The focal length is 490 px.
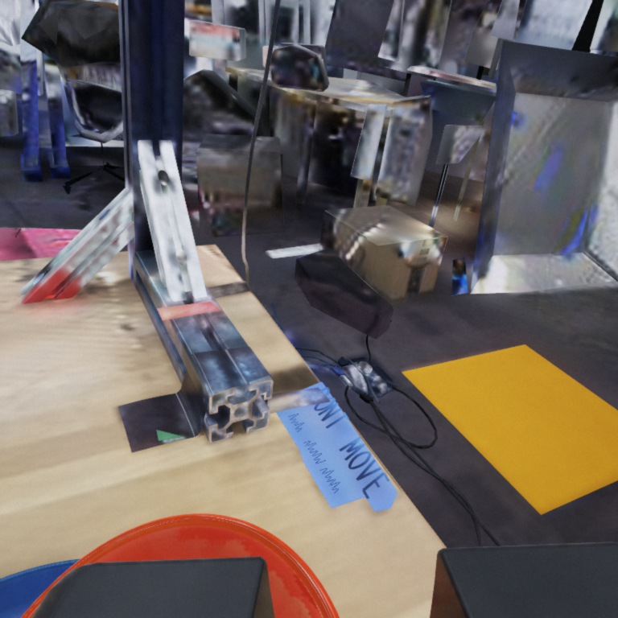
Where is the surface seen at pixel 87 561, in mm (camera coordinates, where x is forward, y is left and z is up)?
(156, 71, -81)

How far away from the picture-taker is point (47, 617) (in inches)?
1.60

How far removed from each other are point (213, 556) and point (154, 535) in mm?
22

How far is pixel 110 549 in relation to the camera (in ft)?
0.517

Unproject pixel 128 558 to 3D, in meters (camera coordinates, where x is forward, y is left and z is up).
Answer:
(0.162, 0.060, -0.083)

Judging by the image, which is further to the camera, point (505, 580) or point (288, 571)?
point (288, 571)

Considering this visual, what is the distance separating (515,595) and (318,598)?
0.107 meters

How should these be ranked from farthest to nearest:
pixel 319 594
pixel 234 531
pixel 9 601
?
pixel 9 601
pixel 234 531
pixel 319 594

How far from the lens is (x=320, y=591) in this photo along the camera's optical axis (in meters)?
0.132

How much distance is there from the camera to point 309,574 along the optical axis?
0.136 metres

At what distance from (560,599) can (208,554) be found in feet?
0.494

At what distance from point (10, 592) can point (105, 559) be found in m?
0.106

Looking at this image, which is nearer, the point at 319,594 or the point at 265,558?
the point at 319,594

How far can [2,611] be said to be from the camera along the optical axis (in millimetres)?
222

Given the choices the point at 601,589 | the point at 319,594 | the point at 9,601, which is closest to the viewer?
the point at 601,589

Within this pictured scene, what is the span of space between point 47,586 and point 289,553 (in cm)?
15.8

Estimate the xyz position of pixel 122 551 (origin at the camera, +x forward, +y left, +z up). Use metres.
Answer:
(0.160, 0.061, -0.080)

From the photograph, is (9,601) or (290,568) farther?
(9,601)

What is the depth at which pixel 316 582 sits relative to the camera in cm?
13.4

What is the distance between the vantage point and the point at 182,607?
0.041m

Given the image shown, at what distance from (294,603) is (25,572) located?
0.145 meters

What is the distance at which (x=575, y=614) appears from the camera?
1.50 inches

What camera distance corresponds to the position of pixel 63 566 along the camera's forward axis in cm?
22.9
